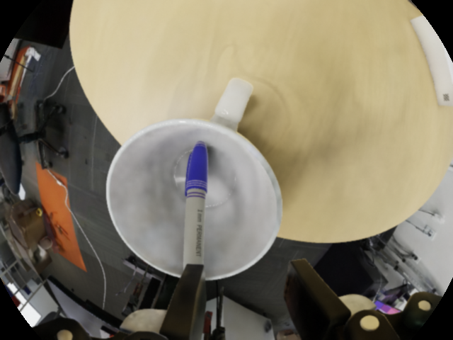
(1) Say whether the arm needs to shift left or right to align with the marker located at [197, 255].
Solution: Left, judging by the image.
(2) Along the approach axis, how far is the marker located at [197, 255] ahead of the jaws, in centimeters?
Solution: Approximately 5 cm.
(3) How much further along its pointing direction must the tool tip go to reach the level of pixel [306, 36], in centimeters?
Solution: 8 cm or so.
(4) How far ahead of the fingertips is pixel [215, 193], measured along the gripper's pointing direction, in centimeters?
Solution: 12 cm along the approach axis.
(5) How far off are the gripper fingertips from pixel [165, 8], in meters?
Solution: 0.26 m away.
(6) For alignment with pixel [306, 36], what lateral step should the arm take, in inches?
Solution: Roughly 3 in right for pixel [306, 36].
